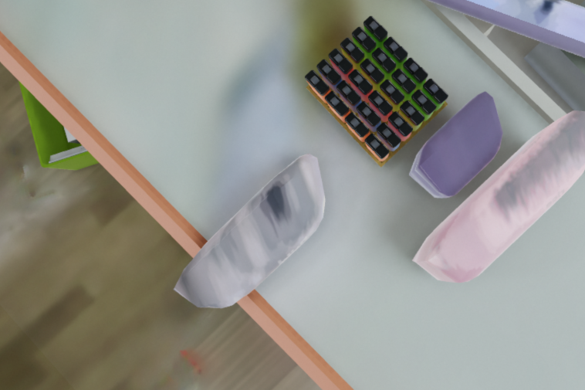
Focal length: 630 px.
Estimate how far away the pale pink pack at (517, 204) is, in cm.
47.2
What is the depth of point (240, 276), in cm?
50.9
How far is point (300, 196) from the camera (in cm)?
51.0
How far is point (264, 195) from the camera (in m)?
0.501
